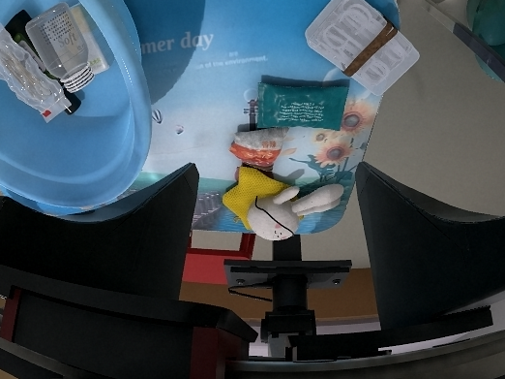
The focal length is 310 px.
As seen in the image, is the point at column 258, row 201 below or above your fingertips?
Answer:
In the image, the point at column 258, row 201 is below the fingertips.
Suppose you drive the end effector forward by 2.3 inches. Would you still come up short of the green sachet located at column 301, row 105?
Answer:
Yes
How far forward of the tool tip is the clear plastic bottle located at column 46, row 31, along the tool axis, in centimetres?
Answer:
About 9.4 centimetres.
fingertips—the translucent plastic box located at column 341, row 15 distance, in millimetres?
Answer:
135 millimetres away.
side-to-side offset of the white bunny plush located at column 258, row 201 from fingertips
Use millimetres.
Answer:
Something like 19 millimetres left.
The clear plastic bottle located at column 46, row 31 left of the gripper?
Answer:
Yes
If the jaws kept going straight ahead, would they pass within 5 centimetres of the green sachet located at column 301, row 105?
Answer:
No
